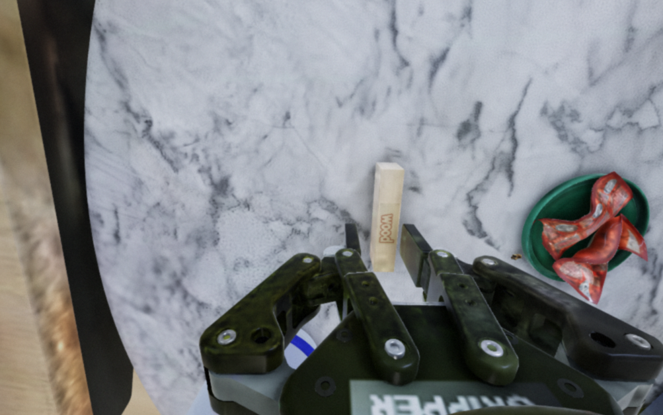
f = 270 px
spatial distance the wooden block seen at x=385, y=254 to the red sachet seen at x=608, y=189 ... 16 cm.
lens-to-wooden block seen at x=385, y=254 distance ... 19 cm.
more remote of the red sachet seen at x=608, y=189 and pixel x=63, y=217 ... Pixel x=63, y=217.
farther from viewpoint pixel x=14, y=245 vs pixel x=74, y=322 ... Pixel x=74, y=322.
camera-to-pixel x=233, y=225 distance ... 21 cm.
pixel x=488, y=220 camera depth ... 20 cm.
